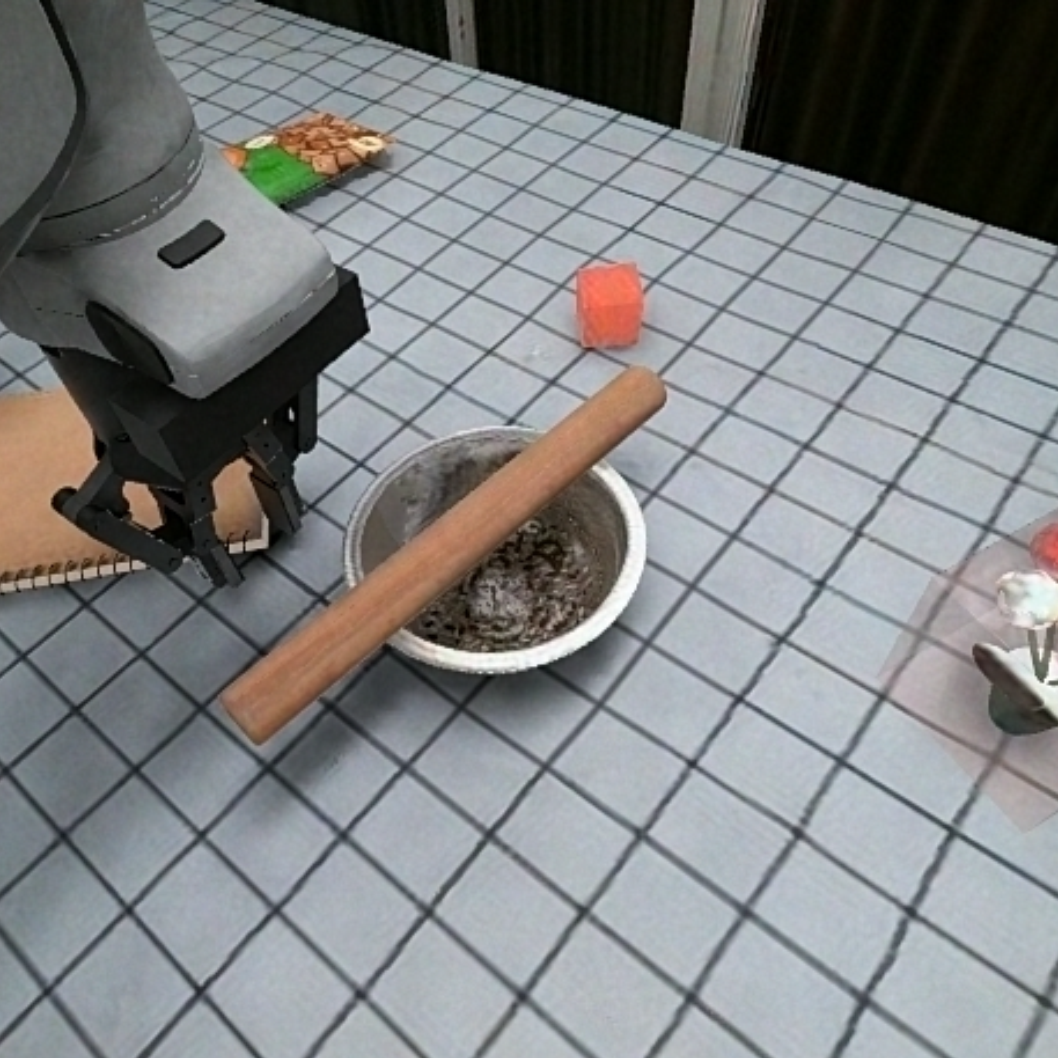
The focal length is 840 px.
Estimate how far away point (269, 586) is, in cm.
43.8
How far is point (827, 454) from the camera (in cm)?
45.8
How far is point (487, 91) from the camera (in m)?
0.727
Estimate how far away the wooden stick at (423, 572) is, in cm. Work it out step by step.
True span ≈ 24.4 cm
Edges: (234, 724), (662, 381)
Apparent span = √((662 - 234)² + (724 - 381)²) = 548 px
Depth = focal length × true span / apparent span = 840 × 24.4 / 548 = 37.4 cm
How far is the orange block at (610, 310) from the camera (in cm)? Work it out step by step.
True span ≈ 4.8 cm
Edges: (607, 266), (613, 344)
Apparent span = √((613 - 607)² + (344 - 266)²) = 78 px
Depth = focal length × true span / apparent span = 840 × 4.8 / 78 = 51.7 cm
